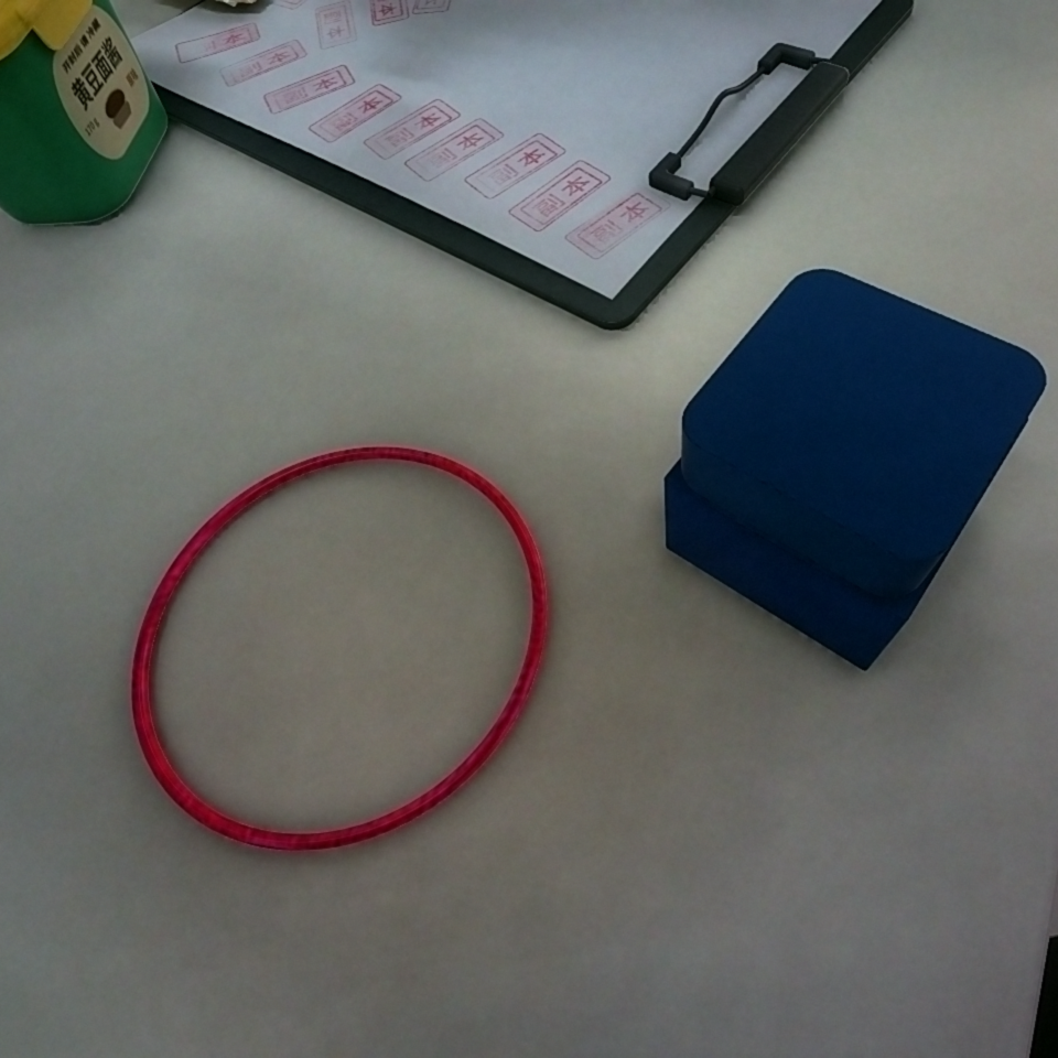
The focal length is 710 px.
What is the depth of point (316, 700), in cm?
19.0
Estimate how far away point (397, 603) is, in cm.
20.1
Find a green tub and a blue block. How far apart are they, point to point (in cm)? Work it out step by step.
Green tub: pixel (8, 148), depth ≈ 25.9 cm
Blue block: pixel (853, 371), depth ≈ 15.5 cm
Offset in the image plane ≈ 29.0 cm
Depth offset = 25.9 − 15.5 = 10.4 cm
Distance = √(offset in the image plane² + depth offset²) = √(29.0² + 10.4²) = 30.8 cm
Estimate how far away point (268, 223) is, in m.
0.283
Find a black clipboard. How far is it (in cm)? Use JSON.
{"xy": [846, 58], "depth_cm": 29.2}
